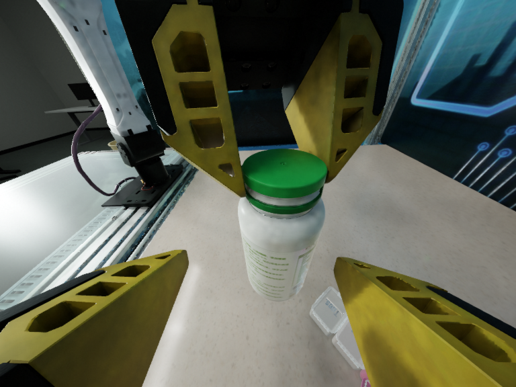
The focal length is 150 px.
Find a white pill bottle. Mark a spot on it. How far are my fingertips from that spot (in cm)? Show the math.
Where the fingertips would meet: at (260, 261), depth: about 9.3 cm
White pill bottle: at (282, 185), depth: about 5.7 cm
Ahead = object depth - fingertip depth = 5.7 - 9.3 = -3.6 cm
Right of the fingertips: about 0.8 cm
Down from the fingertips: about -4.5 cm
Straight-line distance = sqrt(ahead^2 + right^2 + down^2) = sqrt((-3.6)^2 + 0.8^2 + (-4.5)^2) = 5.8 cm
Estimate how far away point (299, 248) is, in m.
0.07
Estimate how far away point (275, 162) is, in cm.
7.3
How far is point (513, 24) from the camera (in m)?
0.29
